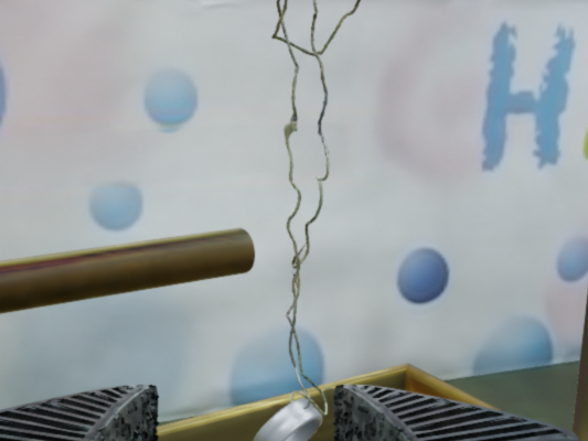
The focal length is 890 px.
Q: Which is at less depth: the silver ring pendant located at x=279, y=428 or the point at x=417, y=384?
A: the silver ring pendant located at x=279, y=428
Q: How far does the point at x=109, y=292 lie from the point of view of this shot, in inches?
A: around 11.4 in
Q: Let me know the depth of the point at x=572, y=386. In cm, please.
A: around 56.0 cm
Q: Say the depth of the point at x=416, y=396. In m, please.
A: around 0.160 m
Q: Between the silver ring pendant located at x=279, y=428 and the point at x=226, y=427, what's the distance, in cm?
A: around 16.5 cm
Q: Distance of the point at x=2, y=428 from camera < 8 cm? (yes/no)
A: no
